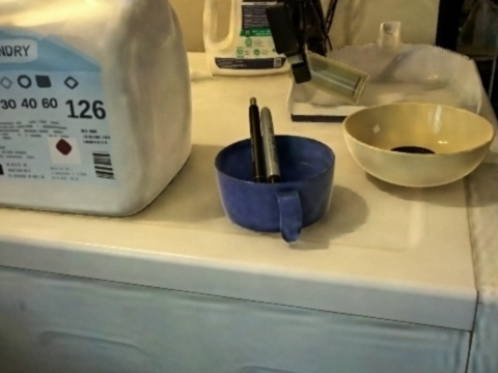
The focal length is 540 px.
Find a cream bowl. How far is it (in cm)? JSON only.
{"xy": [382, 128], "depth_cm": 58.7}
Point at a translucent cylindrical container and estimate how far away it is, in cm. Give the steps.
Position in the image: (344, 76)
Edges: (325, 93), (338, 62)
Span in pixels = √((338 − 325)² + (93 − 62)²) = 34 px
True span ≈ 4.4 cm
Depth = focal length × true span ÷ span in pixels = 540 × 4.4 ÷ 34 = 69.9 cm
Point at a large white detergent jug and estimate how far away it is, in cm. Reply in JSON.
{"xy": [70, 86], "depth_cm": 44.6}
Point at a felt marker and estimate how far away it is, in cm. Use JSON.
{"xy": [268, 146], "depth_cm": 49.9}
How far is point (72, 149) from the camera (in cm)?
47.2
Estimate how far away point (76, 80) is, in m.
0.44
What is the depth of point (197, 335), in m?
0.46
